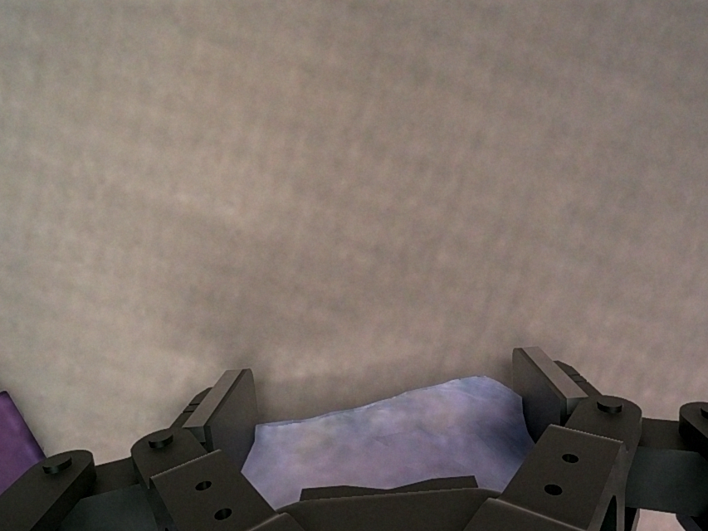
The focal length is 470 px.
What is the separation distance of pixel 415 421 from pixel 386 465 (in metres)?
0.016

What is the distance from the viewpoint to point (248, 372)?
143mm

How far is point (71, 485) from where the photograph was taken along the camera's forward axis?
9.1cm

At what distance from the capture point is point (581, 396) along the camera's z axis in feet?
0.347

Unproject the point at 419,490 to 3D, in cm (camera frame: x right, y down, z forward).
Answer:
(1.1, 3.9, 8.1)

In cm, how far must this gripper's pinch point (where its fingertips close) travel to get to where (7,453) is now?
12.2

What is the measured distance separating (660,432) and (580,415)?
0.017m

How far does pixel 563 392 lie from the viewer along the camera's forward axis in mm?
109

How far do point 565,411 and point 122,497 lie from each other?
9.6cm

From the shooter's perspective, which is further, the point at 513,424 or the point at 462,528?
the point at 513,424

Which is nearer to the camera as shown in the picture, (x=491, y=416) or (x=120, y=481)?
(x=120, y=481)

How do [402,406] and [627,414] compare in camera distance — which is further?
[402,406]

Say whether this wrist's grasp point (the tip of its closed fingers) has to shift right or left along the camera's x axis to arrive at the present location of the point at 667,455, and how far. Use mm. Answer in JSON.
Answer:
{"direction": "right", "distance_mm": 52}

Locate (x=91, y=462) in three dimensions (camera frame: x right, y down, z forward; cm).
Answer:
(-5.3, 4.0, 9.9)

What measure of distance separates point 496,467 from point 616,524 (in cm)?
4.8

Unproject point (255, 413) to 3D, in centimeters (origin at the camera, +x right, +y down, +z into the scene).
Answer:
(-3.0, 4.6, 14.6)

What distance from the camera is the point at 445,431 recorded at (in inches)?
5.26

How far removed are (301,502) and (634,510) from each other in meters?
0.069

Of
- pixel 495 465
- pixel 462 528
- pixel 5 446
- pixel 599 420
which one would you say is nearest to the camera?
pixel 462 528

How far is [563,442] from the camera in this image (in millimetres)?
79

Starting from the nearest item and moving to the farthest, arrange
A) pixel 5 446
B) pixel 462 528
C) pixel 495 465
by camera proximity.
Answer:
pixel 462 528 → pixel 495 465 → pixel 5 446

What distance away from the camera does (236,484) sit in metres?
0.077

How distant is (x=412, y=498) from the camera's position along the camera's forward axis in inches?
3.07

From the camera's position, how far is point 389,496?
7.9 cm

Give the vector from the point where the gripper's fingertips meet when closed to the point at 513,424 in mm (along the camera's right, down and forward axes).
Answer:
(36, 9, -16)

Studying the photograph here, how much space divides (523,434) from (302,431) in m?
0.064
